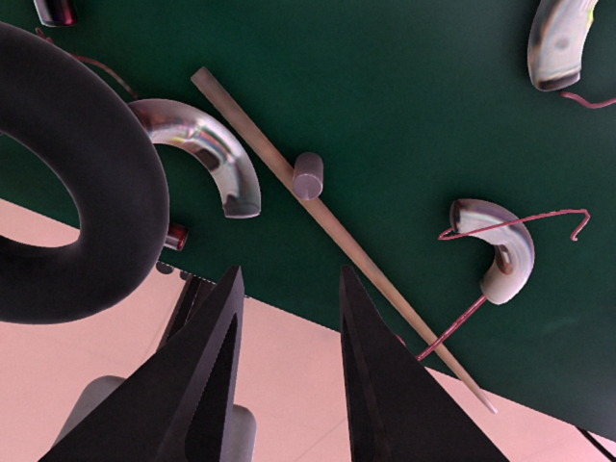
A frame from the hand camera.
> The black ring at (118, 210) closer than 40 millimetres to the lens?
no
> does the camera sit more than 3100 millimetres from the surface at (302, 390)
no
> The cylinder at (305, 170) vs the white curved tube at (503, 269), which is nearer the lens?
the cylinder
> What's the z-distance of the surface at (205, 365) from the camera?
92 millimetres
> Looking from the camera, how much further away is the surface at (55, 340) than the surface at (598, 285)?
1195 millimetres
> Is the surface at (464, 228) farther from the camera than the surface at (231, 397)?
yes
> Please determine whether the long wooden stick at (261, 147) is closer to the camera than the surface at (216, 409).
no
